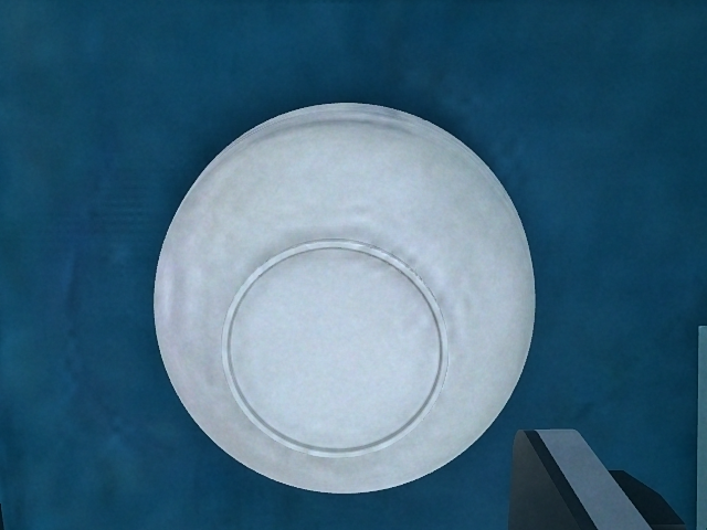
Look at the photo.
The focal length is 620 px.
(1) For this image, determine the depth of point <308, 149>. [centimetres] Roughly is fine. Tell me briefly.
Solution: 15 centimeters from the camera.
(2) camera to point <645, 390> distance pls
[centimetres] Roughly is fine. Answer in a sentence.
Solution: I'd estimate 20 centimeters.
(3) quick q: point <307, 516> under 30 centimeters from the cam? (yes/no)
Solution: Yes.
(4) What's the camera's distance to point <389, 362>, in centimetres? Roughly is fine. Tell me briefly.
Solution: 14 centimeters or so.
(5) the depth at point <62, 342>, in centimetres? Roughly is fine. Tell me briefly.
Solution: Looks like 21 centimeters.
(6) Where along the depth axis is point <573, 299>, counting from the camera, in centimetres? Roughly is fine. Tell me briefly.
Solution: Close to 20 centimeters.
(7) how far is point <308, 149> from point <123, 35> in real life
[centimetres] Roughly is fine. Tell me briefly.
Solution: Straight line: 8 centimeters.
